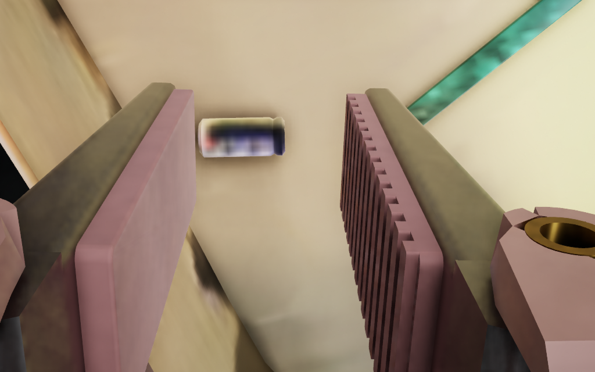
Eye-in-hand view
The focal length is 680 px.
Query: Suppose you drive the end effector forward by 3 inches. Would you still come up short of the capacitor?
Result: No
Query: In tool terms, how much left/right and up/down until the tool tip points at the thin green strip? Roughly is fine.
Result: Slide 2 inches to the right and 1 inch up.
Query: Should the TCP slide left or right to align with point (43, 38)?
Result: Hmm, left.
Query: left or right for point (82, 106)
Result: Left, judging by the image.
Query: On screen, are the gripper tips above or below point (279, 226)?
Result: In the 2D image, the gripper tips are above point (279, 226).
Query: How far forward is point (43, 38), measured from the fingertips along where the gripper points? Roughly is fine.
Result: Still 1 inch.
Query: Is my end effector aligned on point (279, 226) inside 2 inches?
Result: Yes
